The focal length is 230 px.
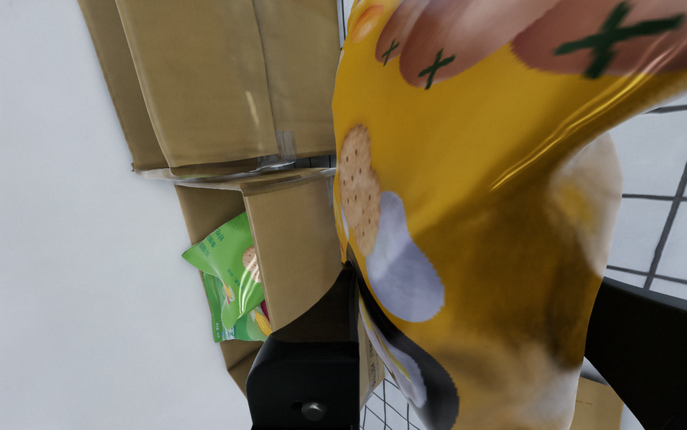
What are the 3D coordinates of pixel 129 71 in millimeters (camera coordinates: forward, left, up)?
(250, 232, 155)

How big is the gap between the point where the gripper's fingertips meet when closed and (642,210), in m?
0.132

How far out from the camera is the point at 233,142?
17.2cm

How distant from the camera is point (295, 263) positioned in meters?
0.187

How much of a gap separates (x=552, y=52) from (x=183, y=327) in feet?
1.395

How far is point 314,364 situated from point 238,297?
0.262 meters

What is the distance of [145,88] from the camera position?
0.435ft

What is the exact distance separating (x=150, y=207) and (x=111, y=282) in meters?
0.094

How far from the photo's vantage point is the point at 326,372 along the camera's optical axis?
0.148ft

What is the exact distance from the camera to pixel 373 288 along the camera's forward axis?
64 mm

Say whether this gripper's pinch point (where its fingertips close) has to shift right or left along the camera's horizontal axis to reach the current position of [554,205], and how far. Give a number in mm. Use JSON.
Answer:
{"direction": "left", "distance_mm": 18}

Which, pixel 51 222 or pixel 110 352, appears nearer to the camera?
pixel 51 222

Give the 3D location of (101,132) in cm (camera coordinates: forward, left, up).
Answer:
(24.6, 25.9, 8.8)

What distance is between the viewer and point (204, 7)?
147mm

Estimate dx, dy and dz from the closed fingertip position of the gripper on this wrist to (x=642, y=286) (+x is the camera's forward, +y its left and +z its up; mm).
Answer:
(26, -136, -14)

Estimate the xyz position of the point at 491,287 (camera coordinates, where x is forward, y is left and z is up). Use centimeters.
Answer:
(4.5, -2.9, -1.4)

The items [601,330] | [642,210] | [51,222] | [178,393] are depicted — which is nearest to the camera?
[601,330]

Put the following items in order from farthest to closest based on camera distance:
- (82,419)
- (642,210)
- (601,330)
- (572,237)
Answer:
(82,419) → (642,210) → (601,330) → (572,237)

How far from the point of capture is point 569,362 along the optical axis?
0.061 meters

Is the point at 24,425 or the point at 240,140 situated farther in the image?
the point at 24,425

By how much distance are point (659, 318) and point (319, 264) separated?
0.590 ft

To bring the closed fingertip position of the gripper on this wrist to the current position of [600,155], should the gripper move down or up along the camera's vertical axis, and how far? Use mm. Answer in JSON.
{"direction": "up", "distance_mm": 40}

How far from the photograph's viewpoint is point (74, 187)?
9.31 inches

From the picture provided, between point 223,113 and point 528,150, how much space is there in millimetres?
185

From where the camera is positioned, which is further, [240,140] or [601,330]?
[240,140]

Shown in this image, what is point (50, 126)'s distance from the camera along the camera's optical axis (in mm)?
222

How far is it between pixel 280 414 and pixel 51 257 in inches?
13.12
